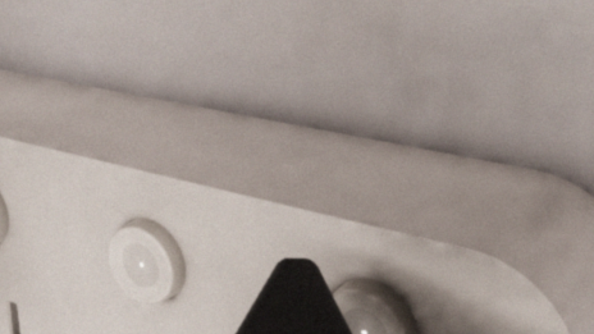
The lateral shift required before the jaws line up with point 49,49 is 0.05 m to the left.
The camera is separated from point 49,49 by 0.19 m.
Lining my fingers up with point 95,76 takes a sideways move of 0.04 m to the left.
